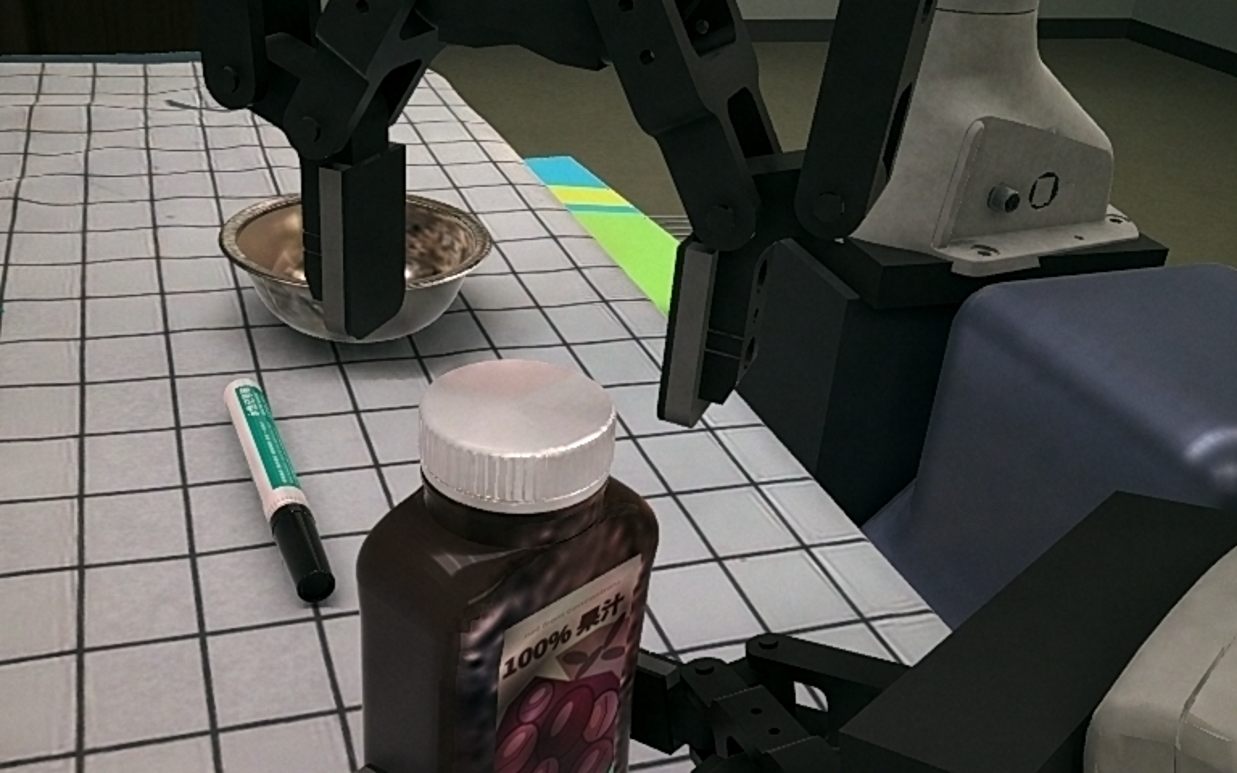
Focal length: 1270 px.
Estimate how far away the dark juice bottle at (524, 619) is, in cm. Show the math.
True span ~ 6.6 cm
Endpoints: (360, 619), (643, 619)
Apparent span = 643 - 360 = 283 px
Distance from the camera = focal length * true span / apparent span = 1270 * 6.6 / 283 = 29.6 cm
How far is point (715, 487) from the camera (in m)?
0.545
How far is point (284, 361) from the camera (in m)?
0.613
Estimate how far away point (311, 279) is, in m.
0.265
